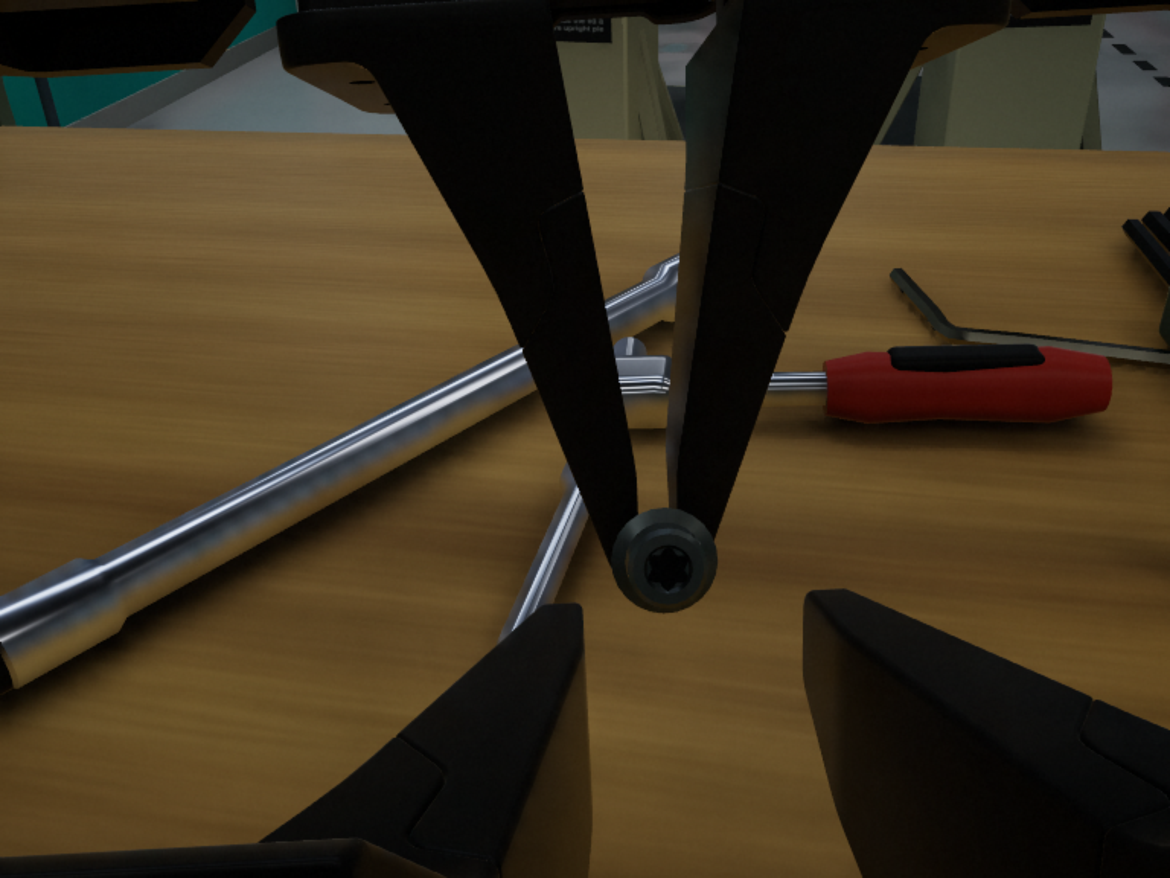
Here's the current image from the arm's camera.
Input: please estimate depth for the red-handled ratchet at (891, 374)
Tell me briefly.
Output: The red-handled ratchet at (891, 374) appears at a camera distance of 303 millimetres.
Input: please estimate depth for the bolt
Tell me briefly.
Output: The bolt appears at a camera distance of 128 millimetres.
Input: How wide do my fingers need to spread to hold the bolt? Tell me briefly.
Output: The real width of the bolt is roughly 13 millimetres.
